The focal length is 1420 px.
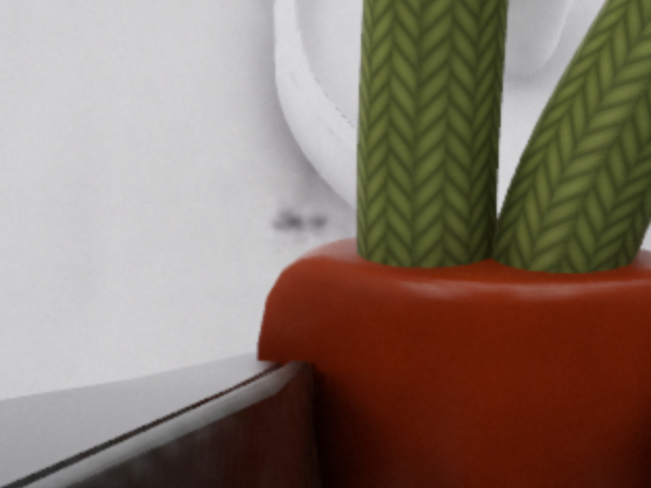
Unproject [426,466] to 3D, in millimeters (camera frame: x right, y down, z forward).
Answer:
(5, 11, 72)

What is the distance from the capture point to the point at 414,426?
7.2cm

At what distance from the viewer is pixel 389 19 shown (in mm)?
69

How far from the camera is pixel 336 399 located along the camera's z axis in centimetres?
7.4

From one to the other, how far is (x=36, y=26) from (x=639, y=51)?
155 mm

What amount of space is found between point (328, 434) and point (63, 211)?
13.0 centimetres

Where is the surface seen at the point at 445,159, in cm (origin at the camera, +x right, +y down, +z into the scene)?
(0.6, -0.4, 7.0)

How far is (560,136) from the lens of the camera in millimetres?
69

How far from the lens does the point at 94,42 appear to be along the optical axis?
208mm

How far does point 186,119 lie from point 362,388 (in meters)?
0.135

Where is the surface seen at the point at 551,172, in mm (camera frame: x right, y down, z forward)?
(11, -4, 69)

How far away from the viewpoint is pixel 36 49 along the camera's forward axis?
0.207 m

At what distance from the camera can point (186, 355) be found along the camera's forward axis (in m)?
0.192

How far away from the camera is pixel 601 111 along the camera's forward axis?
2.66 inches

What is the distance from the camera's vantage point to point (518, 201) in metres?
0.071

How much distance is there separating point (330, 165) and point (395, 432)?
123 millimetres
